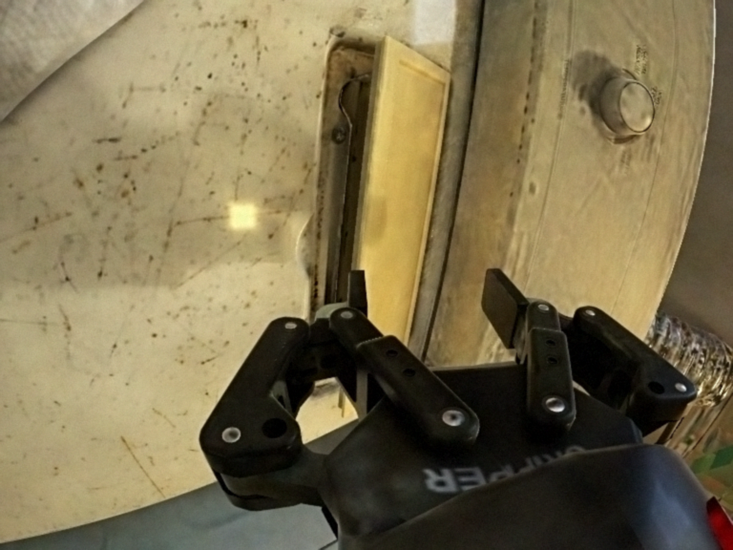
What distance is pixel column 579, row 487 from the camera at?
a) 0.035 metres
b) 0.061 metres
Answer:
a) 0.035 metres
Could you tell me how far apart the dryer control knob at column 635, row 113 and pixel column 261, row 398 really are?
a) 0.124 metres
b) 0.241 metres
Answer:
b) 0.241 metres
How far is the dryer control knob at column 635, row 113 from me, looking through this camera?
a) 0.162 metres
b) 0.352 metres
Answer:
a) 0.162 metres
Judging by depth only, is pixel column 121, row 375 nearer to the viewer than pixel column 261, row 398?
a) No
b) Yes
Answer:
a) No
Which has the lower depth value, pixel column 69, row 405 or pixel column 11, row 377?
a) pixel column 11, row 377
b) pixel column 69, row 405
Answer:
a) pixel column 11, row 377
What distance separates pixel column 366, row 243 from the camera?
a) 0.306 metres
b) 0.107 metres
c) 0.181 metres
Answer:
c) 0.181 metres
